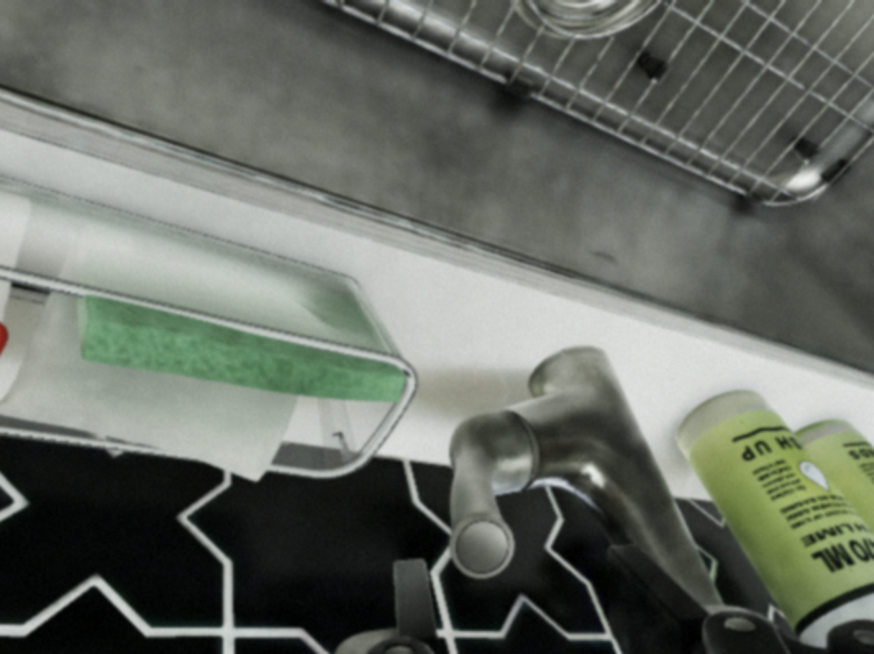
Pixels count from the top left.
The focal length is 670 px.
Query: what depth is the green sponge seen at <127, 327> at
Report lengths in centimetres.
Result: 19.0 cm
Query: what depth is the taller green bottle seen at <781, 487> at
Report lengths in centimetres.
Result: 36.8 cm
Query: what depth is the sink bottom grid at
Report lengths in centimetres.
Result: 58.5 cm
Query: what depth is the faucet seen at <579, 430> at
Report lengths in centimetres.
Result: 30.8 cm
Query: How wide does the green sponge seen at <127, 327> measure? Report lengths in centimetres.
Result: 1.8 cm
Query: Whats the length of the green sponge seen at <127, 327>
Report lengths in centimetres.
Result: 10.8 cm
